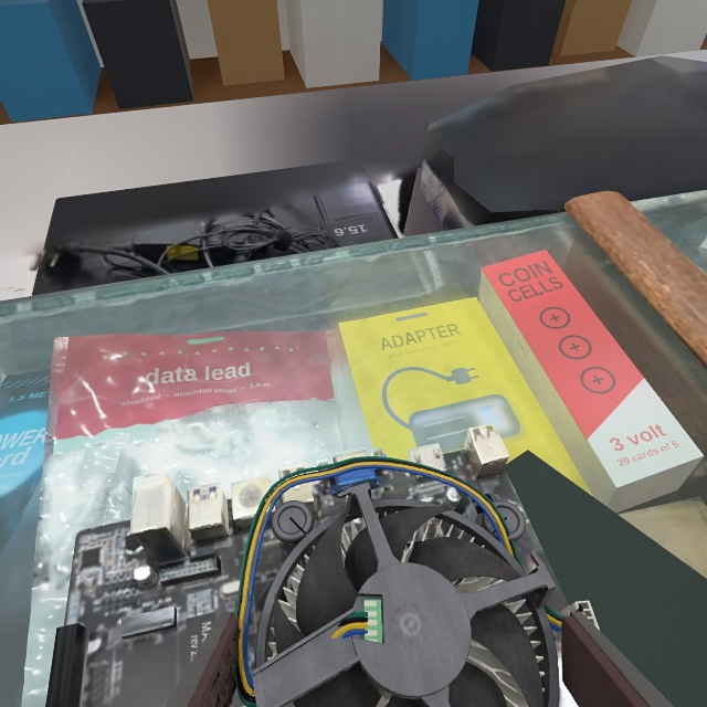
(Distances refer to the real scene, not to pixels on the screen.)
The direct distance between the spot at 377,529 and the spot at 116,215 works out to 20.5 inches.
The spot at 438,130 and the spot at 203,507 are 20.7 inches apart.
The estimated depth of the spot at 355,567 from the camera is 6.4 inches.
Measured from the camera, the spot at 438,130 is 22.9 inches away.
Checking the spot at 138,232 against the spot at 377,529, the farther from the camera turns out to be the spot at 138,232.
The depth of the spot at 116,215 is 21.6 inches.
